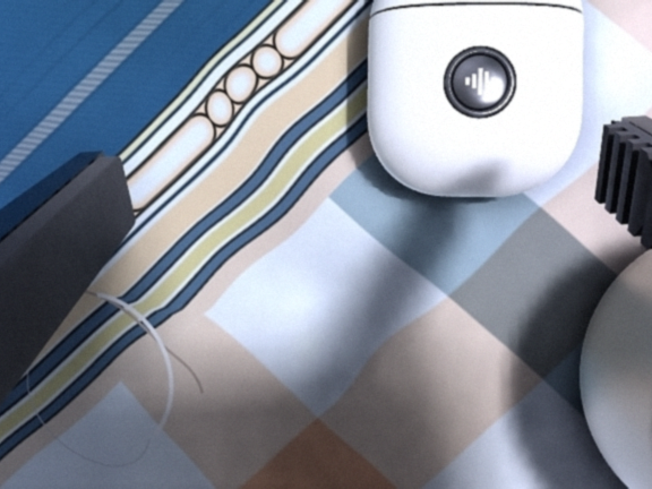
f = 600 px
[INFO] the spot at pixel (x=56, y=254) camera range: 3 inches.
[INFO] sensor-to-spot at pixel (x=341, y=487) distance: 6 inches.
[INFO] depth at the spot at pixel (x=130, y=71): 6 inches.
